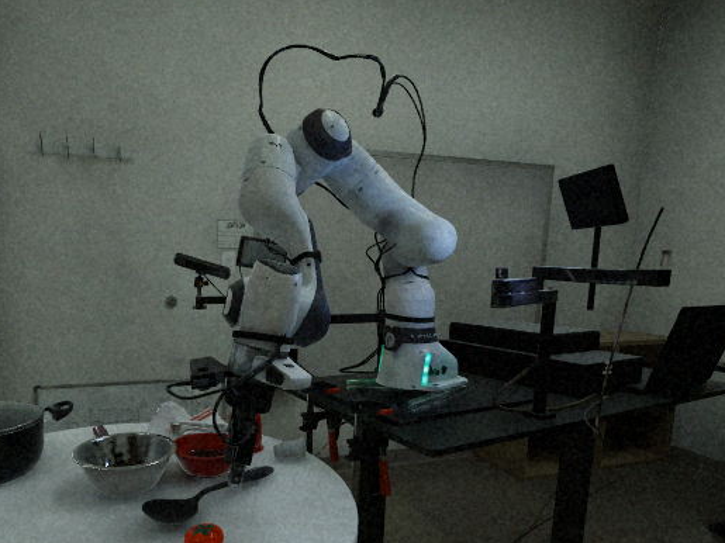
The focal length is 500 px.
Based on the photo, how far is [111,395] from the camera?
216.7 cm

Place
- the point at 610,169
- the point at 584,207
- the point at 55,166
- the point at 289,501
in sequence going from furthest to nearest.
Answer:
the point at 55,166 → the point at 584,207 → the point at 610,169 → the point at 289,501

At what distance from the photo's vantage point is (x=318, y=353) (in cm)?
268.9

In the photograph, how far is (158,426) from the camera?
115.2 cm

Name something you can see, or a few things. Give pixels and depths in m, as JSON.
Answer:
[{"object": "silver bowl", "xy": [147, 446], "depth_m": 0.955}]

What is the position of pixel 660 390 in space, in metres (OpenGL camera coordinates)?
(0.764, -0.338, -1.499)

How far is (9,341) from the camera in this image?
1962 millimetres

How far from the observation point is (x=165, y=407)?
3.821 ft

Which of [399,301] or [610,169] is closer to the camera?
[610,169]

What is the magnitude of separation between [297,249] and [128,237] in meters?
1.632

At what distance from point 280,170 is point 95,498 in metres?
0.699

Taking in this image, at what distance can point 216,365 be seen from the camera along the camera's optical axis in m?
0.721

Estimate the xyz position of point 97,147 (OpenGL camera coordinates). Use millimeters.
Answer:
(-1198, 549, -2147)

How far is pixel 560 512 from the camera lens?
5.533 feet

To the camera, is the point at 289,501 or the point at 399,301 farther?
the point at 399,301

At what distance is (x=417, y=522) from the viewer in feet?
7.424

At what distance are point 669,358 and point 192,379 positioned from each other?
1.276 metres

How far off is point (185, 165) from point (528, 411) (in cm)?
187.4
